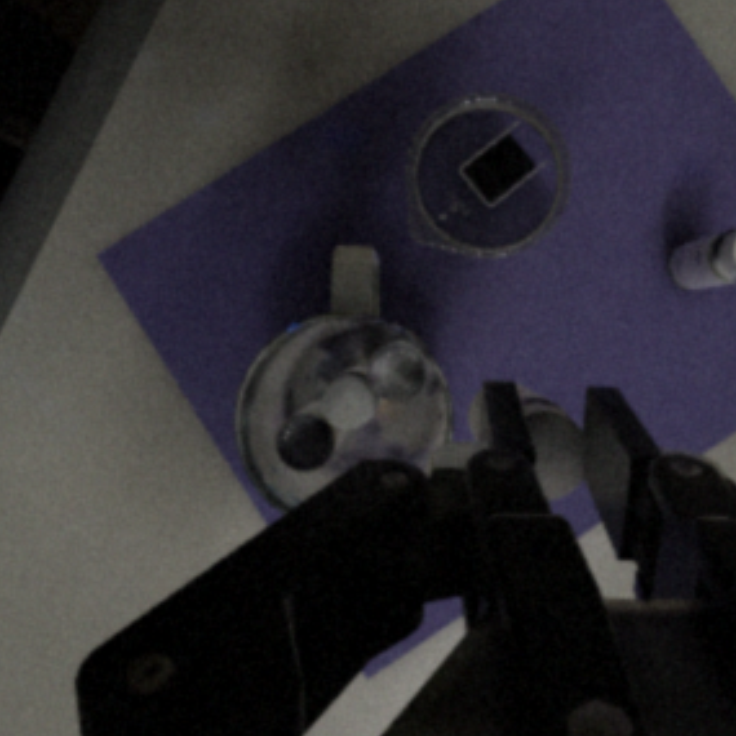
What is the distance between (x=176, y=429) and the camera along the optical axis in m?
0.390

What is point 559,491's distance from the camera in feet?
0.546

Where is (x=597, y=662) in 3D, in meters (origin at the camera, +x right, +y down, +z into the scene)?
(0.024, 0.030, 0.075)

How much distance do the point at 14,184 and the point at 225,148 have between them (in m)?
0.116

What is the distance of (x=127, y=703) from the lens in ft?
0.253

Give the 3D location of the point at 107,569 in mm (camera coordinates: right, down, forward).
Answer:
(-132, 102, 396)

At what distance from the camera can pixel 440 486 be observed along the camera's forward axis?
0.125 metres

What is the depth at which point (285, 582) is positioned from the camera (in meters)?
0.094

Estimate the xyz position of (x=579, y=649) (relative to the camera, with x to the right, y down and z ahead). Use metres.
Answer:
(0.023, 0.029, 0.077)

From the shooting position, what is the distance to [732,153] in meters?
0.357

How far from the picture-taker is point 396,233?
1.224ft

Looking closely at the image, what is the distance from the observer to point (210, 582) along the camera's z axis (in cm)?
9.4

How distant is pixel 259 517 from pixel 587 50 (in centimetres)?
30.3

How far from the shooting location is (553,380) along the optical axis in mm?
371
